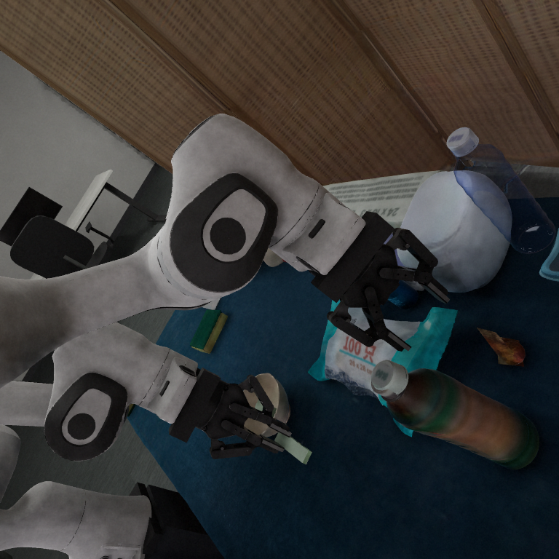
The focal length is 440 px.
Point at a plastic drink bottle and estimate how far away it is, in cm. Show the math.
Position in the image: (463, 410)
Endpoints: (444, 440), (466, 386)
Size in the image = √((466 - 444)² + (440 - 386)²) = 58 px
True size ≈ 5.8 cm
Depth = focal length · true size / size in the image = 440 · 5.8 / 58 = 44.0 cm
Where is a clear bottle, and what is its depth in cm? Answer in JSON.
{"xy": [478, 169], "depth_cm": 50.0}
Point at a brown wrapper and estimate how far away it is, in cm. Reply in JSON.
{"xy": [504, 351], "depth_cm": 55.0}
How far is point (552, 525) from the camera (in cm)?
44.4
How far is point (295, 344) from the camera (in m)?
0.881
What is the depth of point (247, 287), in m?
1.140
